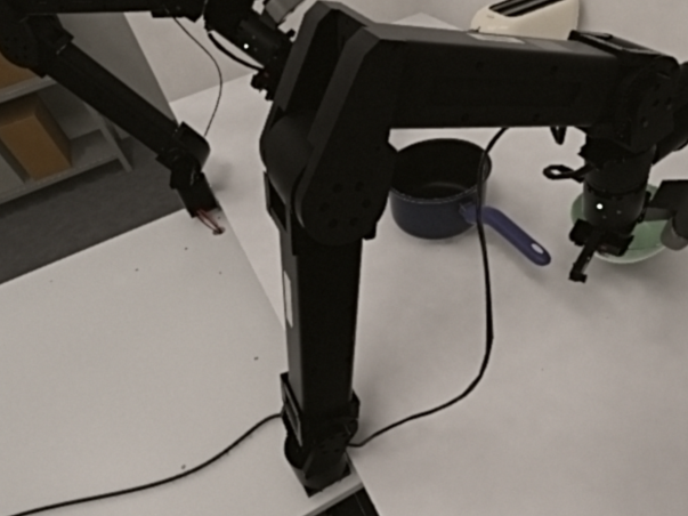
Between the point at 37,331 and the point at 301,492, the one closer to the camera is the point at 301,492.
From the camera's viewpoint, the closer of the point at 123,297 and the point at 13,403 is the point at 13,403.
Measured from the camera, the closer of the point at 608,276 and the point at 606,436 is the point at 606,436.
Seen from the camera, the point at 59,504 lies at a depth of fifty-seven centimetres.
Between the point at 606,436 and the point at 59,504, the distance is sixty-three centimetres.
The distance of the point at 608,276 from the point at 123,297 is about seventy-six centimetres.
